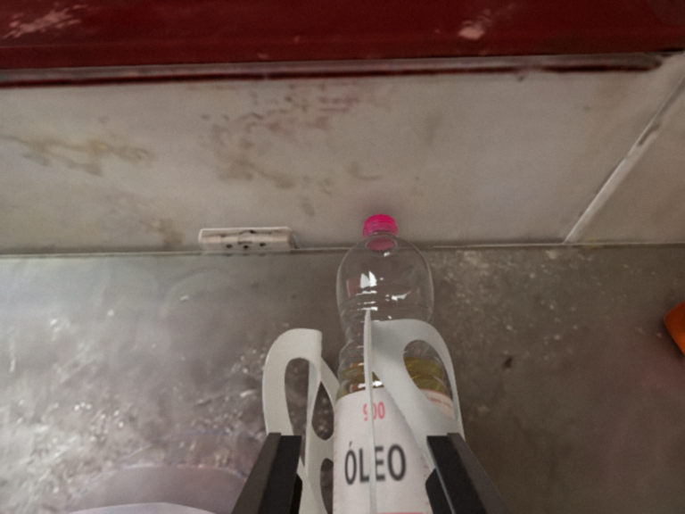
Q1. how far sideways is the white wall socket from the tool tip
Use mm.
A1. About 107 mm left.

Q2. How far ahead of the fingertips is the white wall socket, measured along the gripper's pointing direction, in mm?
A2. Looks like 222 mm.

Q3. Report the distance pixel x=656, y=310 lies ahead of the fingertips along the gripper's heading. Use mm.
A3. 195 mm forward.

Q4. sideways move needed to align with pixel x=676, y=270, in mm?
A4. My estimate is 283 mm right.

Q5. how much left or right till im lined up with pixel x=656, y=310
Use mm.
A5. Just about 250 mm right.

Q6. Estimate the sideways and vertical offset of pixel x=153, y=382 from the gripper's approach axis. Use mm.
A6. Move the gripper 148 mm left and 36 mm down.

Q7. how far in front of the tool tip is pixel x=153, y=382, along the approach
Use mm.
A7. Looks like 158 mm.

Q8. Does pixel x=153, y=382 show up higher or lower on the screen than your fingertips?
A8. Pixel x=153, y=382 is higher in the picture.

